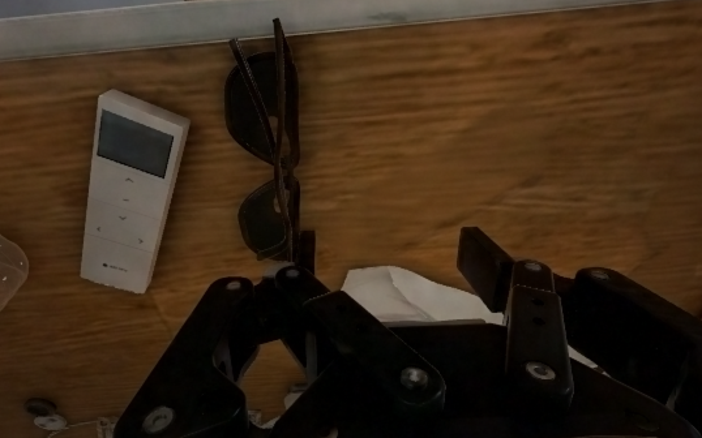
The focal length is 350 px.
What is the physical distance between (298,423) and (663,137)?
0.862ft

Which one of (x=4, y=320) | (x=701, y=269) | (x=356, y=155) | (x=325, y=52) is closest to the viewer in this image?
(x=325, y=52)

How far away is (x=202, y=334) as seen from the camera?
0.286 ft

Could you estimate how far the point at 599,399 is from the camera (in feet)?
0.25

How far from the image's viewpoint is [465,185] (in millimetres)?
227

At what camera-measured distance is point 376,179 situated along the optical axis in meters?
0.22

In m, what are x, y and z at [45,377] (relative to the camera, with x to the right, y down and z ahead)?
(-0.276, 0.143, 0.300)

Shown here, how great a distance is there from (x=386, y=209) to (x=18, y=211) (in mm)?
233

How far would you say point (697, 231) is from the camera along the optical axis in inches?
10.43

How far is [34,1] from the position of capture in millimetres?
347

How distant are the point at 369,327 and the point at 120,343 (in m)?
0.29

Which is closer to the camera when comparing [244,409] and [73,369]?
[244,409]

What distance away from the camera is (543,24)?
17.9 cm

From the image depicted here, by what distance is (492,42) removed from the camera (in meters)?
0.18

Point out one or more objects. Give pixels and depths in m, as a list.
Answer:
- sunglasses (245, 108): 0.186 m
- white remote control (152, 163): 0.184 m

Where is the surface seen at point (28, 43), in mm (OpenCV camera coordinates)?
(-161, -88, 166)

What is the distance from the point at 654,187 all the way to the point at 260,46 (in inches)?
10.17

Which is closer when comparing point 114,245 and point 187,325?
point 187,325
